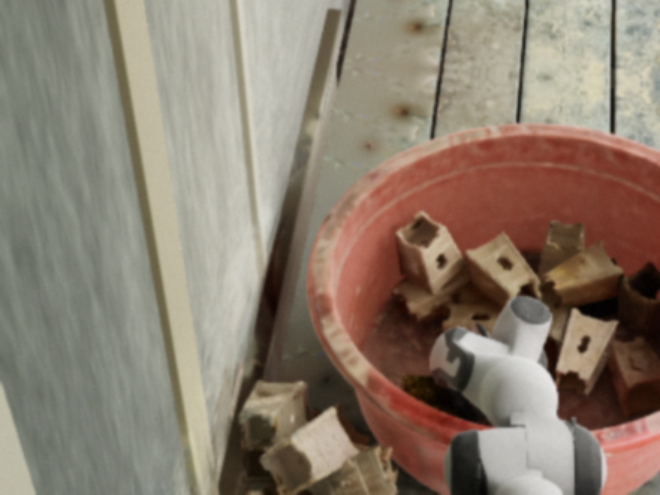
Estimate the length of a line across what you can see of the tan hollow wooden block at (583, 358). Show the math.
True size ≈ 13.4 cm
Endpoints: (575, 390), (594, 318)
Size in pixels = √((594 − 575)² + (390 − 318)²) = 74 px
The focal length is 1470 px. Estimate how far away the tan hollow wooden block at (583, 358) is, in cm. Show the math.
Distance = focal length × true size ÷ size in pixels = 1470 × 13.4 ÷ 74 = 266.2 cm
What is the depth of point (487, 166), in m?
2.758
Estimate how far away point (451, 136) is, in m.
2.702
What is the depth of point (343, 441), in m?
2.275
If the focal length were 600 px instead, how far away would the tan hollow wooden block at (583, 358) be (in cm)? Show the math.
Distance = focal length × true size ÷ size in pixels = 600 × 13.4 ÷ 74 = 108.6 cm
